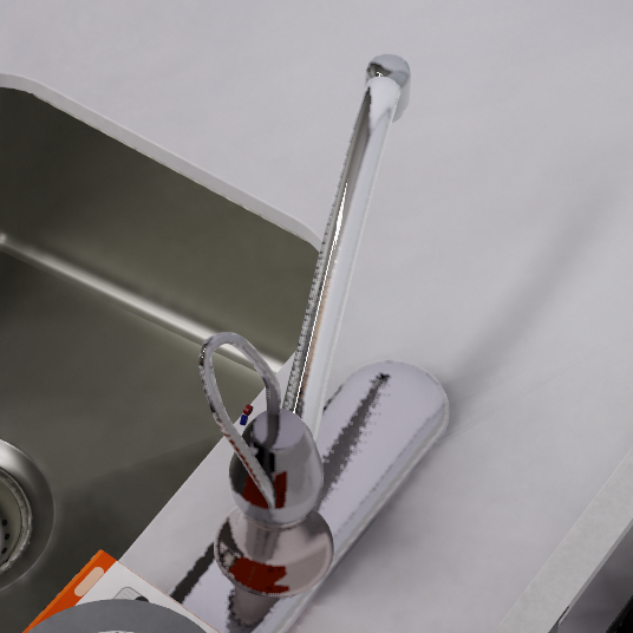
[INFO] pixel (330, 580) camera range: 5.7ft
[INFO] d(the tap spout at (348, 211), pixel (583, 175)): 0.7ft
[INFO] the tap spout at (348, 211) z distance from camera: 5.7ft
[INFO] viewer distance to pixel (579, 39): 6.5ft
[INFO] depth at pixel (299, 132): 6.3ft
